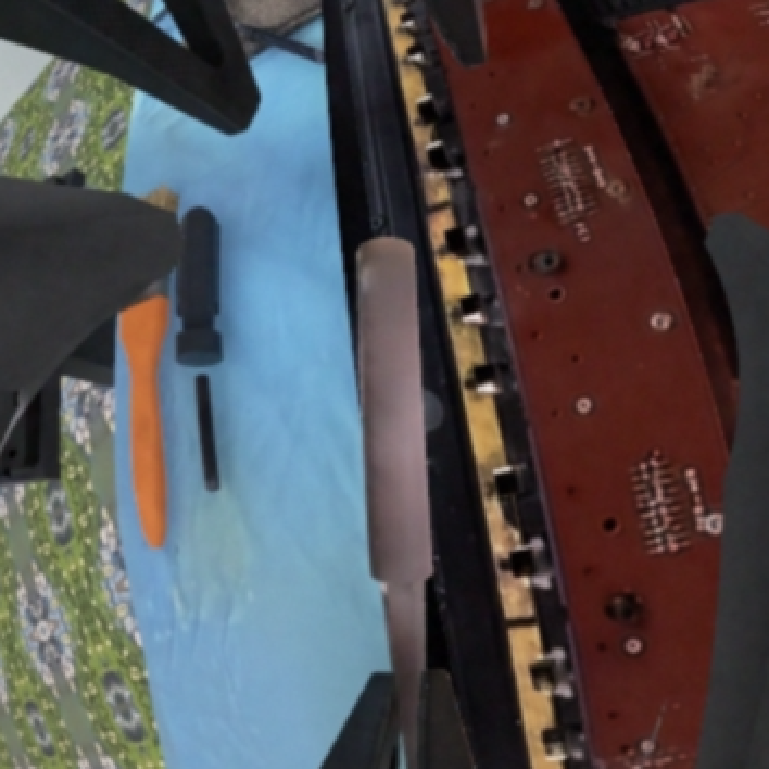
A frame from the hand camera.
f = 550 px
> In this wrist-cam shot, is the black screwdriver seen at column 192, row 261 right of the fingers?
No
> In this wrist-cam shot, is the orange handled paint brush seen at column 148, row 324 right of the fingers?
No
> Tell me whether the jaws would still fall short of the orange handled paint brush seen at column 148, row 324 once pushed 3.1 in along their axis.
Yes
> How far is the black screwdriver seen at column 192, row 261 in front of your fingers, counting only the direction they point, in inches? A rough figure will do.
6 in
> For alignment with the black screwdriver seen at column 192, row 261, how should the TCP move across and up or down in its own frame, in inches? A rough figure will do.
Left: 4 in; up: 2 in
